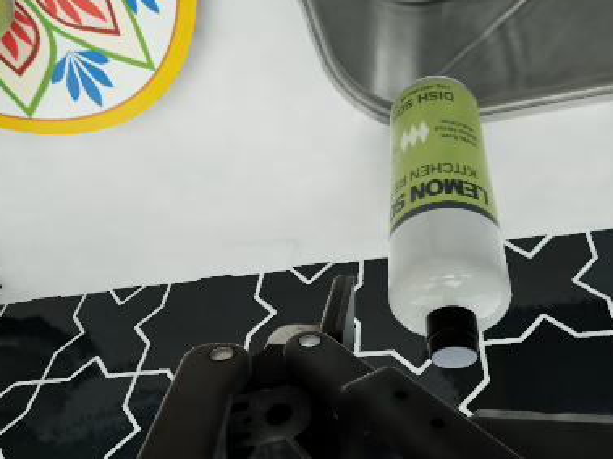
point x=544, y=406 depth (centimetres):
33
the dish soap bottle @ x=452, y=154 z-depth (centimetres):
27
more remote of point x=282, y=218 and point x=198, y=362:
point x=282, y=218
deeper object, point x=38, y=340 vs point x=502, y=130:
point x=38, y=340
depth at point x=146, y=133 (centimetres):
40
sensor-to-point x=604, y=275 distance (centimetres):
38
